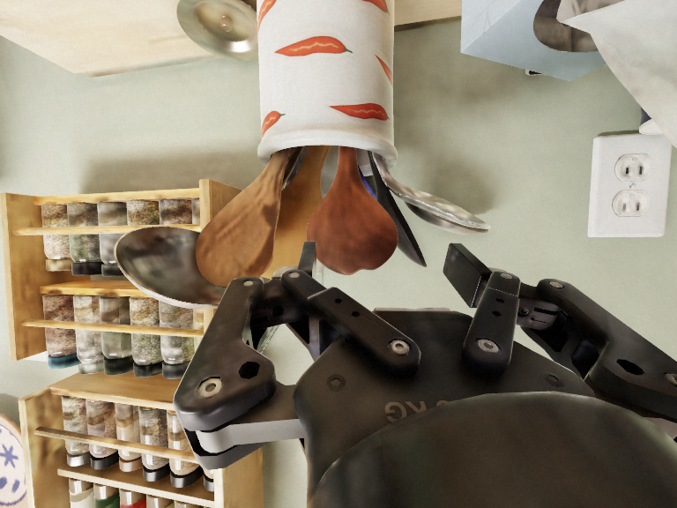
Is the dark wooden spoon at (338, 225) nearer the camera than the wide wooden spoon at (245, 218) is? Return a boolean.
true
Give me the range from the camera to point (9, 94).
44.5 centimetres.
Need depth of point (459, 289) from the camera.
It's roughly 14.4 centimetres from the lens.
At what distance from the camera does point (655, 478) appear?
Looks like 3.1 centimetres.
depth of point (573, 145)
Depth: 29.9 centimetres.
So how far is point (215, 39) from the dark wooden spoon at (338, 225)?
That's roughly 31.8 centimetres.
